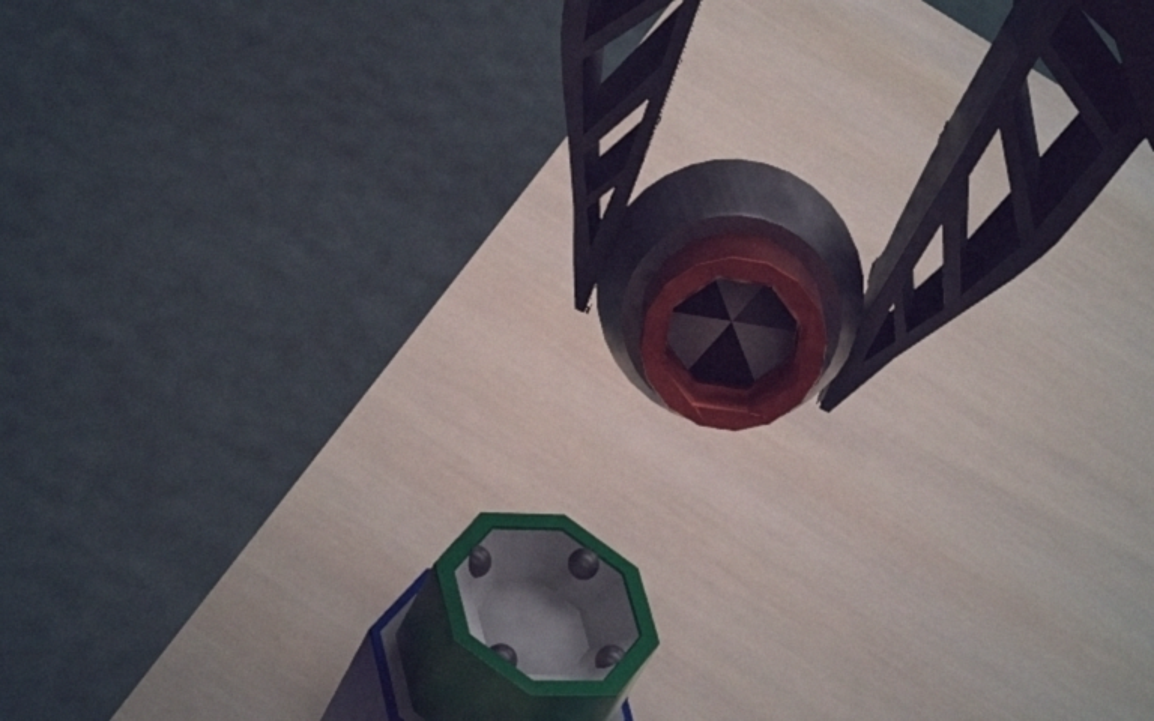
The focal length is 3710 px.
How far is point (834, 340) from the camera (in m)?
0.460
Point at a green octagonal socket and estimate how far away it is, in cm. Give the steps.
Position in the image: (558, 657)
Edges: (404, 616), (652, 616)
Apparent span = 652 - 404 = 248 px
Actual span ≈ 3.3 cm
Depth = focal length × actual span / apparent span = 3710 × 3.3 / 248 = 49.4 cm
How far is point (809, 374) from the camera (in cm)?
45.2
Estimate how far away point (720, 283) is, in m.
0.457
